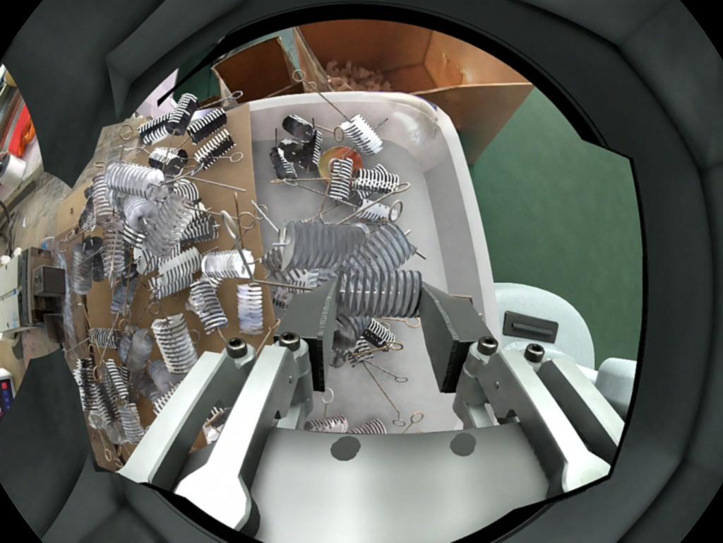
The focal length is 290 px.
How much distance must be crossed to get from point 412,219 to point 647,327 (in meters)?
0.279

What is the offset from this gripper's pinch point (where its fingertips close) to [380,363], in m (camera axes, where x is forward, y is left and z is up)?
(0.133, -0.011, -0.081)

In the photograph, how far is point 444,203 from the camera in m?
0.269

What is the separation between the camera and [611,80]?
0.035 feet

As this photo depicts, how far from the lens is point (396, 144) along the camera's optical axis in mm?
290

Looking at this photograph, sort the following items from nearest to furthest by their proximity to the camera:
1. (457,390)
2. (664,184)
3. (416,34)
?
(664,184) < (457,390) < (416,34)

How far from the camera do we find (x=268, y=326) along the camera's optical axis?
0.224 meters

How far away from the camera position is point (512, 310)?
64.0 centimetres

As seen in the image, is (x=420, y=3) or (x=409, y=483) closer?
(x=420, y=3)

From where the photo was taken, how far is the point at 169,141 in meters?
0.242

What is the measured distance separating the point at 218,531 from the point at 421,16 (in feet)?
0.101

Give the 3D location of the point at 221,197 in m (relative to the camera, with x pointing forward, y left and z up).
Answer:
(0.235, 0.127, 0.067)

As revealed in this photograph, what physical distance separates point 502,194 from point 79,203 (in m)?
1.152

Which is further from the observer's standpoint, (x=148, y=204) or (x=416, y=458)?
(x=148, y=204)

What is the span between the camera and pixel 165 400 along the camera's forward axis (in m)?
0.149

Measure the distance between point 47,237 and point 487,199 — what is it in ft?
3.843

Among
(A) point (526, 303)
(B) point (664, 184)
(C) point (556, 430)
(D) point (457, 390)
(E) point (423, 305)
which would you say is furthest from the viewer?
(A) point (526, 303)

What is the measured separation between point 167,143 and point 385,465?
13.35 inches

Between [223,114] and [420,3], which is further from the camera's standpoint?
[223,114]

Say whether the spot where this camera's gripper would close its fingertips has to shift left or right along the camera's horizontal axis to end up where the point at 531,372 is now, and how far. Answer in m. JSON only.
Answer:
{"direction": "right", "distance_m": 0.027}

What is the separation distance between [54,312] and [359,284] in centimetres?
40.1

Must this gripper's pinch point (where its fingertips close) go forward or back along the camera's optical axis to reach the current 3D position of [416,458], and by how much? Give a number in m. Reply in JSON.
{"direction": "back", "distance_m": 0.094}

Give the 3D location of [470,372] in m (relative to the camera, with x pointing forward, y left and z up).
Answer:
(0.068, -0.028, -0.026)

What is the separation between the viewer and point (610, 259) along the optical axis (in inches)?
36.84

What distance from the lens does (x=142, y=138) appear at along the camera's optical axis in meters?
0.196

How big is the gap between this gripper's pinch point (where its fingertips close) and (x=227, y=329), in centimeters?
15.6

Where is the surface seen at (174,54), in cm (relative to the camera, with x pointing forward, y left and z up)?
(1.0, 1.0, 1.2)
